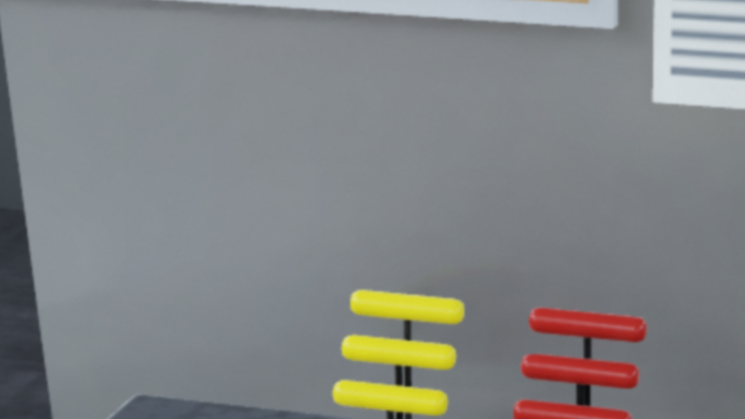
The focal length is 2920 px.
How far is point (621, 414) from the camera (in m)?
2.239
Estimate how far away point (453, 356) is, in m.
2.300
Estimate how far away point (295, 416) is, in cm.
246.5
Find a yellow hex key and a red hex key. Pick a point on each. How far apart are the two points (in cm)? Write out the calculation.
Yellow hex key: pixel (366, 307), depth ≈ 233.0 cm
Red hex key: pixel (548, 370), depth ≈ 226.8 cm
Difference in the image plane ≈ 14.7 cm
Depth difference = 233.0 - 226.8 = 6.2 cm
Distance = √(difference in the image plane² + depth difference²) = √(14.7² + 6.2²) = 16.0 cm
